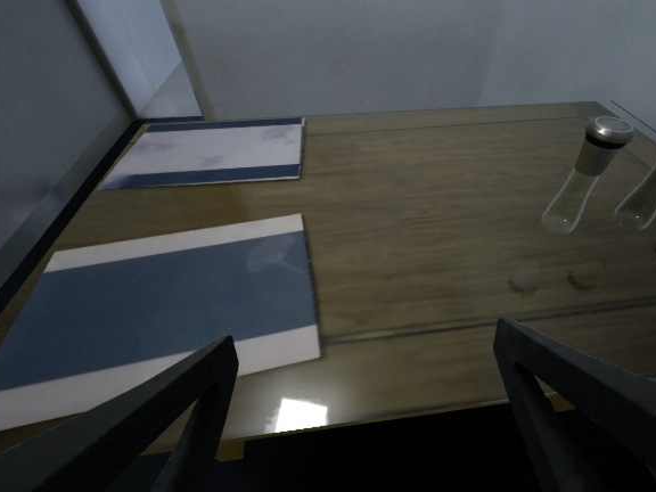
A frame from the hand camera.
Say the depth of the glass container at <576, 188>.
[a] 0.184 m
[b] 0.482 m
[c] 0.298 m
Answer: b
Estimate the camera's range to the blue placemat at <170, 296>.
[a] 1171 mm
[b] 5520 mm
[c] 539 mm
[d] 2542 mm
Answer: c
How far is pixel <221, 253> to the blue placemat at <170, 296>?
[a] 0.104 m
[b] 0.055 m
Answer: a
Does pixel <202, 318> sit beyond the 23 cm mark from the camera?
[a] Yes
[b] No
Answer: a
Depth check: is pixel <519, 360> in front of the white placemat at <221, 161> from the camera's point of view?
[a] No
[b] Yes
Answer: b
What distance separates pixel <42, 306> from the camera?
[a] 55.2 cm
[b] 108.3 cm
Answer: a
